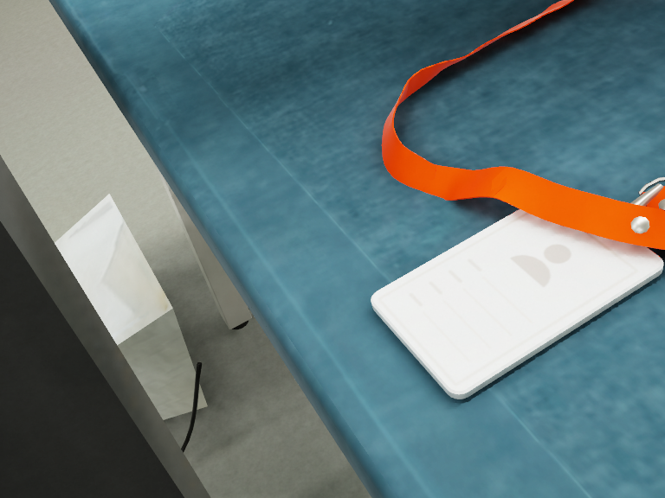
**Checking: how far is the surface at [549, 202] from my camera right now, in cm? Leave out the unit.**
30.0

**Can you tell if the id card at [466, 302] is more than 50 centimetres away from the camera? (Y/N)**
N

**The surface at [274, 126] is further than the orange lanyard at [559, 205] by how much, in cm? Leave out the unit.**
9.0

